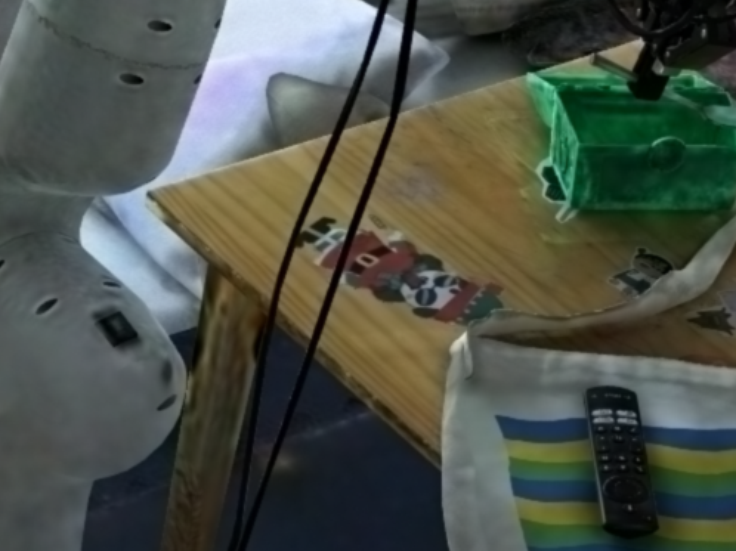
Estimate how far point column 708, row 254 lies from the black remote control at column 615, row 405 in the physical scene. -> The distance is about 0.23 m.
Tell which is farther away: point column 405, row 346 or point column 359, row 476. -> Point column 359, row 476, by depth.
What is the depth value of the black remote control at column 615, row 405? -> It's roughly 2.19 m from the lens.
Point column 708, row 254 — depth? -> Somewhere near 2.37 m.
